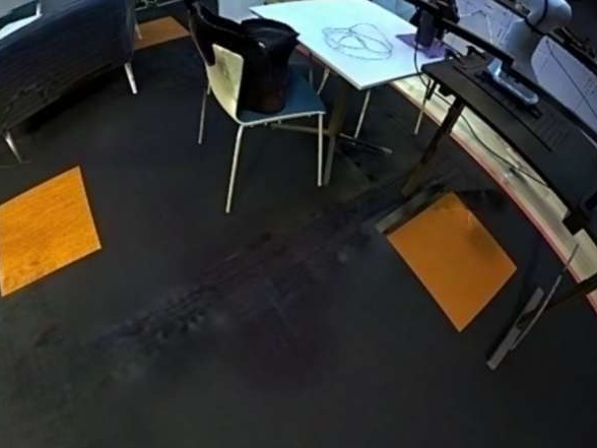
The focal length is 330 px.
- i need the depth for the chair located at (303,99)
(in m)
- Roughly 1.3 metres.
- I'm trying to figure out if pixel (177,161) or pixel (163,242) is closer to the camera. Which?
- Pixel (163,242).
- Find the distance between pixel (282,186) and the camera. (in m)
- Roughly 1.7 metres.
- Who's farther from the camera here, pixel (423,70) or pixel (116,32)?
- Pixel (116,32).
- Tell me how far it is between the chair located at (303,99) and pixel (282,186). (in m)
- Roughly 0.5 metres.
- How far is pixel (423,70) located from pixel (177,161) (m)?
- Roughly 1.3 metres.
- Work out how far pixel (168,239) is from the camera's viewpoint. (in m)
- Roughly 1.4 metres.
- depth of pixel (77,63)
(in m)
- Roughly 1.4 metres.
